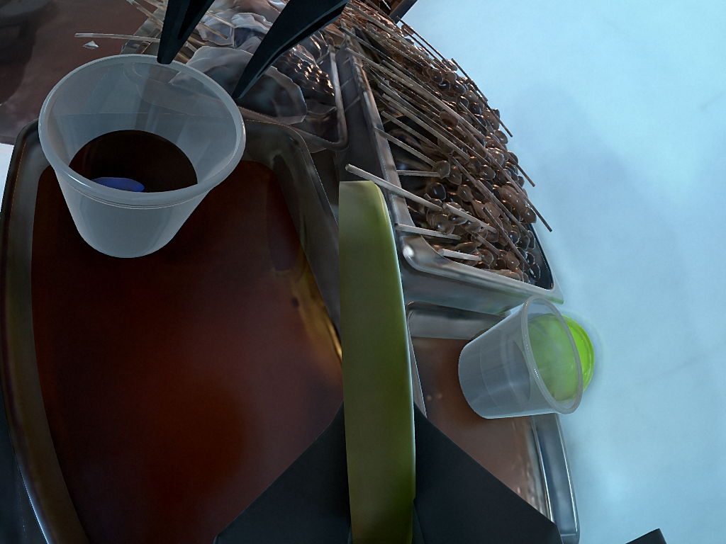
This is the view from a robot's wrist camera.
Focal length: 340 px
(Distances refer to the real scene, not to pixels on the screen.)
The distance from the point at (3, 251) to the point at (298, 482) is 225 millimetres.
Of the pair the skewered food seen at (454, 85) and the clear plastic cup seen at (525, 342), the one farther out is the skewered food.
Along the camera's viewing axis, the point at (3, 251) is 126 millimetres out.
